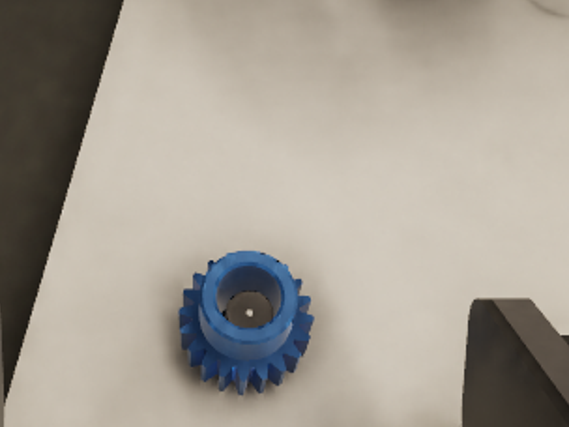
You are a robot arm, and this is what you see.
pixel 75,81 depth (from camera) (metres): 0.219
the small blue gear at 210,298 depth (from camera) (metres): 0.176
pixel 450,233 depth (from camera) (metres): 0.206
pixel 365,12 depth (from camera) (metres): 0.222
pixel 40,272 depth (from camera) (metres): 0.204
